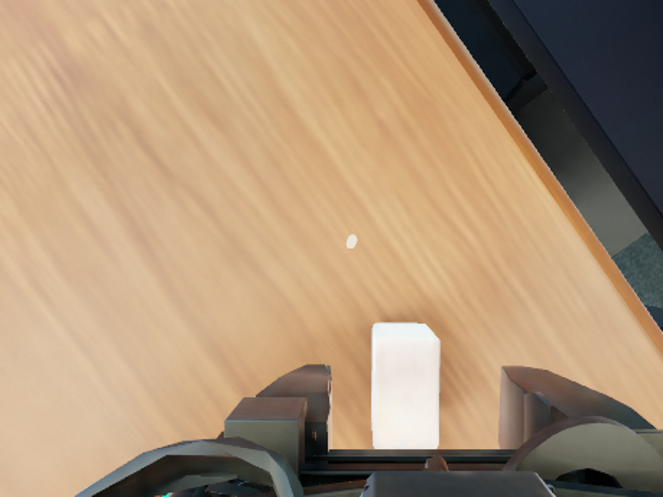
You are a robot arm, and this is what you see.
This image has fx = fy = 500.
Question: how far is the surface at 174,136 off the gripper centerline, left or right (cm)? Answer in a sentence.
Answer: I need to move sideways to line up with the surface at 174,136, and the move is 8.6 cm left.

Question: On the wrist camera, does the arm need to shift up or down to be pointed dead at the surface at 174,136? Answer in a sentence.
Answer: For the fingers to point right at the surface at 174,136, the wrist-cam view says move up.

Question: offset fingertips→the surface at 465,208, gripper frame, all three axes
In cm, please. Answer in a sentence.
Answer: For the tool tip to get to the surface at 465,208, move it 2.4 cm right, 6.0 cm up and 5.6 cm forward.

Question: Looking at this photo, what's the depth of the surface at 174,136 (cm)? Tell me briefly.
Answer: The depth of the surface at 174,136 is 18.8 cm.

